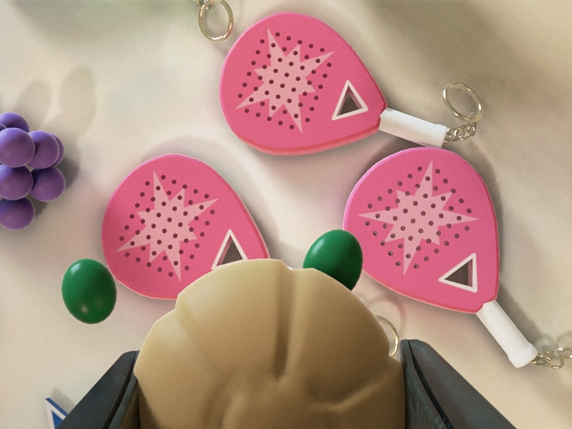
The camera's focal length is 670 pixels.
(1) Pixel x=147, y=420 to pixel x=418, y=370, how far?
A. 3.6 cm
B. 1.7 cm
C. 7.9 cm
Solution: A. 3.6 cm
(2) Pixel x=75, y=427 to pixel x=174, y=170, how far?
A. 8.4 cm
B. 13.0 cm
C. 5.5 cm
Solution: B. 13.0 cm
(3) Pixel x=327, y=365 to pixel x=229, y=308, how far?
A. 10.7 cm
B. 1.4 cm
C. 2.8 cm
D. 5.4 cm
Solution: B. 1.4 cm
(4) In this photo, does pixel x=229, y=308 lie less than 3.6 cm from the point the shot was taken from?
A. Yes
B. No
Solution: B. No
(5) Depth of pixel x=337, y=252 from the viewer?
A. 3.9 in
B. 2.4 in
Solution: A. 3.9 in
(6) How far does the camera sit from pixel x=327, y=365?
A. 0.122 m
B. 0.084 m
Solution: B. 0.084 m
